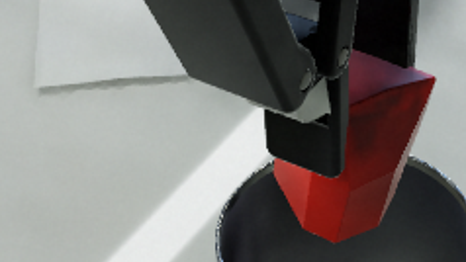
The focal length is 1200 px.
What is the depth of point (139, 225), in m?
0.519
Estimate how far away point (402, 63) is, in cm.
32.9
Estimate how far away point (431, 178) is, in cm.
38.2
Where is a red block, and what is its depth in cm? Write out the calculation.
Location: (396, 122)
Edges: (312, 232), (381, 58)
Span in pixels = √((381 - 312)² + (232 - 58)²) = 187 px
Physical span ≈ 5.3 cm
Distance from the camera = focal length × physical span / span in pixels = 1200 × 5.3 / 187 = 34.0 cm
